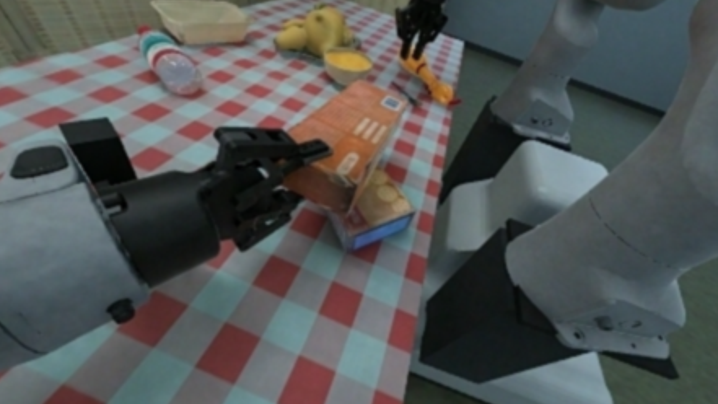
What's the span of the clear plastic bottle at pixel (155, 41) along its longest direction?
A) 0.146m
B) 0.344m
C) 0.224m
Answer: A
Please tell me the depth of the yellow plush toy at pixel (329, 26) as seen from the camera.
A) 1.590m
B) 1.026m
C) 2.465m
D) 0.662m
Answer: D
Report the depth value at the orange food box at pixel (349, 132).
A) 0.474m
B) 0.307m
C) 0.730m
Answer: B
